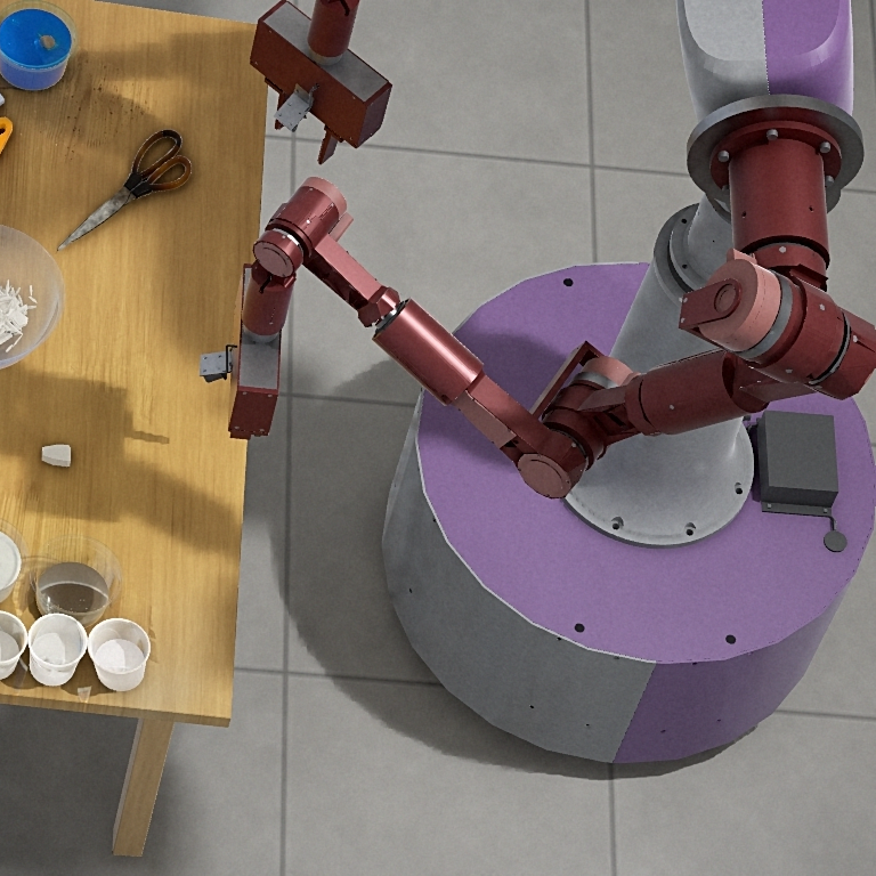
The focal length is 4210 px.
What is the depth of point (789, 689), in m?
5.12
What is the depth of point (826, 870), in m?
5.07
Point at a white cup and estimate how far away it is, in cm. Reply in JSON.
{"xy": [49, 660], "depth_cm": 449.0}
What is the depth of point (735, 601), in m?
4.90
